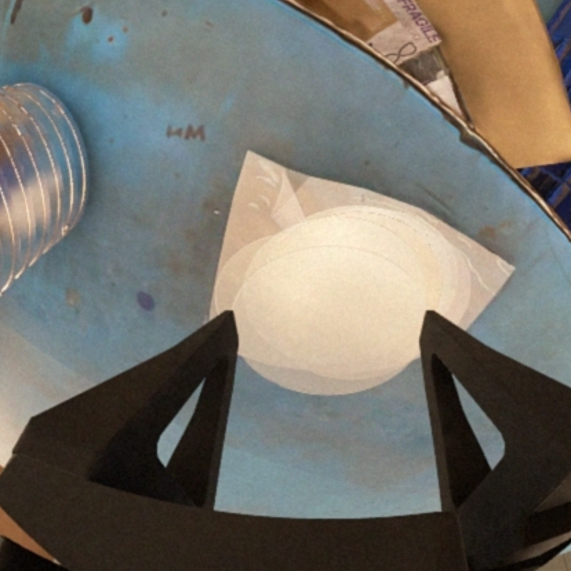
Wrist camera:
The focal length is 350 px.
Of the white disc at (342,339) and the spot at (221,0), the camera is farther from the white disc at (342,339).
The distance from the camera to the spot at (482,440) is 20.3 centimeters.
The range offset of the spot at (511,29) beyond the spot at (484,509) is 7.7 centimeters.
The camera sees the spot at (189,26) at a depth of 8.6 centimeters.
The picture puts the spot at (560,31) at a depth of 50.3 centimeters.
The spot at (502,124) appears at a camera distance of 20.2 centimeters.
Straight-line distance, the spot at (482,440) to the white disc at (342,339): 17.0 centimeters.
